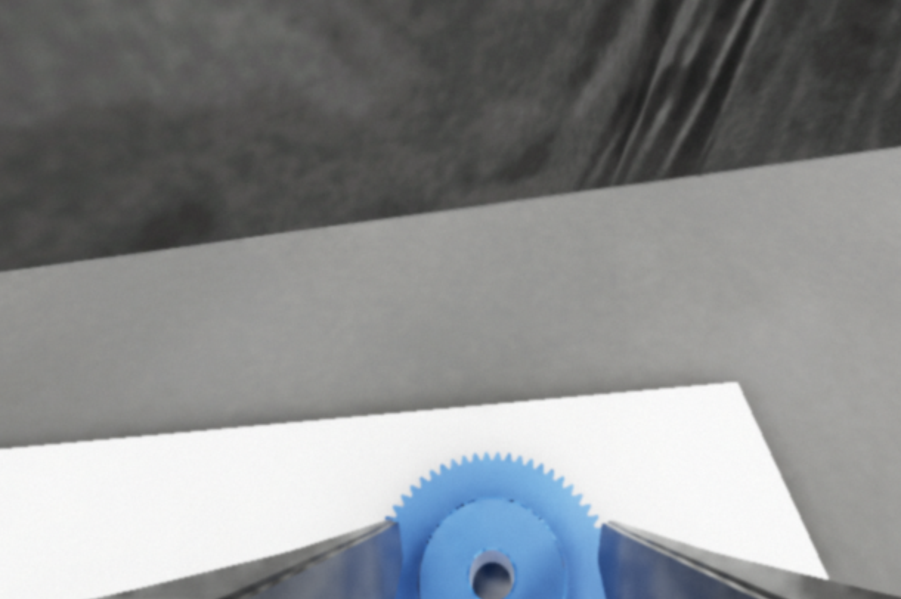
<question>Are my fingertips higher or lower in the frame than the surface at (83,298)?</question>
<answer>Lower.</answer>
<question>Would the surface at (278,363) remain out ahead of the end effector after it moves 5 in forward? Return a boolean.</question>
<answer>False</answer>
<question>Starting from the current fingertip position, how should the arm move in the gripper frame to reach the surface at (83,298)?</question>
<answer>6.5 in to the left, 0.6 in up, 3.8 in forward.</answer>
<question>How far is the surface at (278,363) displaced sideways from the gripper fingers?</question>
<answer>3.1 in to the left.</answer>
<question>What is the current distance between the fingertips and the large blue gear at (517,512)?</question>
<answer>0.5 in.</answer>
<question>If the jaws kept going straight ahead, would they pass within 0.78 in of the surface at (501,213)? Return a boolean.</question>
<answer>False</answer>
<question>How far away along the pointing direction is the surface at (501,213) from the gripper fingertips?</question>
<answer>5.6 in.</answer>
